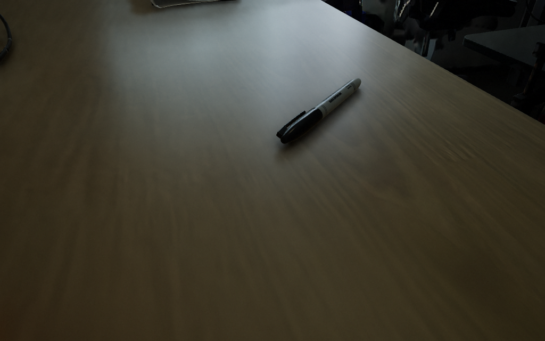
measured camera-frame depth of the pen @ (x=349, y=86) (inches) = 14
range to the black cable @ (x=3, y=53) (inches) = 18
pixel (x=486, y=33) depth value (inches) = 31
